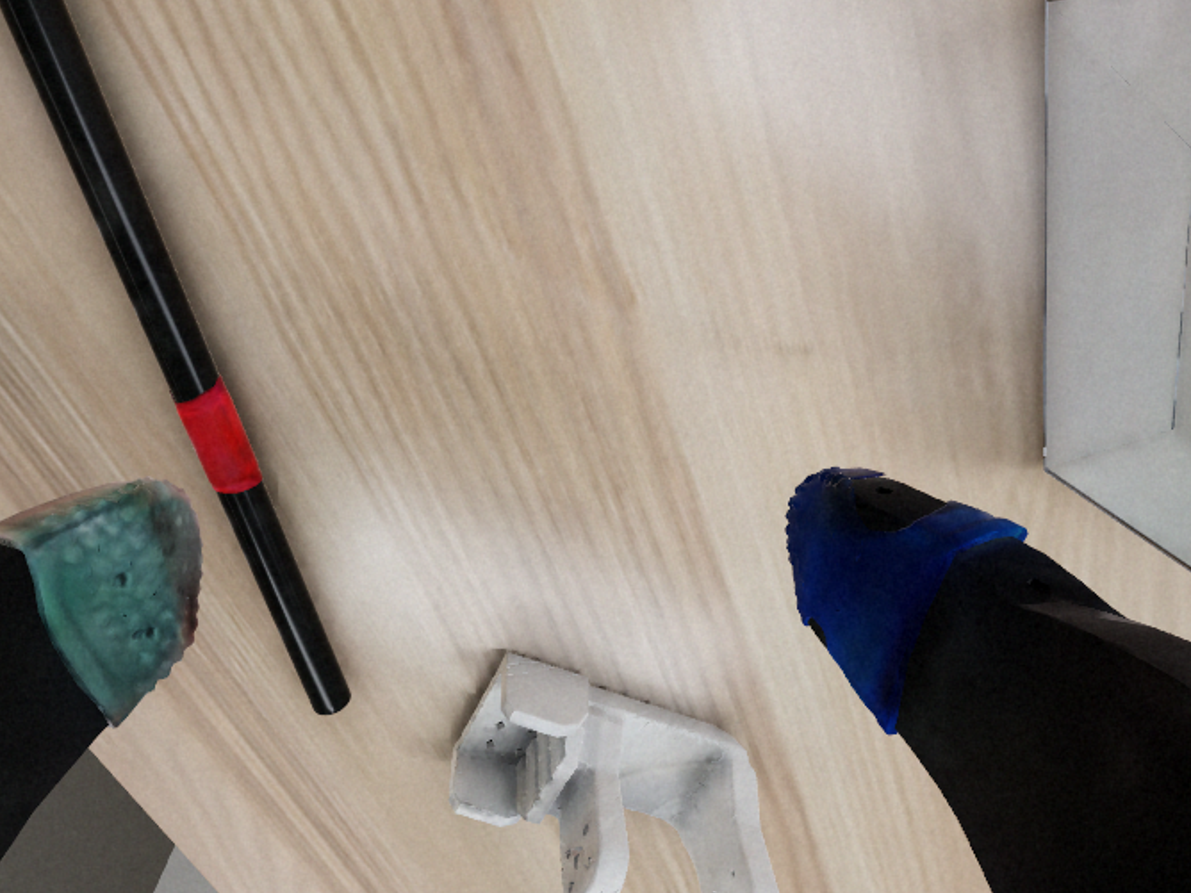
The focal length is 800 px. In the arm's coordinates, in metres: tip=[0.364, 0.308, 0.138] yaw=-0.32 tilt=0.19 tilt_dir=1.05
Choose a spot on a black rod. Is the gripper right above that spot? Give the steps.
Black rod: pixel (109, 168)
Where the gripper would land: (504, 337)
Gap right in the picture ≈ -0.078 m
Gap up in the picture ≈ 0.041 m
Picture right, in the arm's axes = (cos(yaw), sin(yaw)) = (cos(-0.32), sin(-0.32)) = (0.949, -0.315)
Picture up, in the arm's axes = (-sin(yaw), cos(yaw)) = (0.315, 0.949)
Move = gap right × picture right + gap up × picture up = -0.078 × (0.949, -0.315) + 0.041 × (0.315, 0.949) = (-0.061, 0.063) m
Goal = tip + move = (0.364, 0.308) + (-0.061, 0.063) = (0.303, 0.371) m
Length of the move = √((-0.061)² + 0.063²) = 0.088 m
Lined up (within 0.02 m)? 0.088 ≥ 0.02, so no
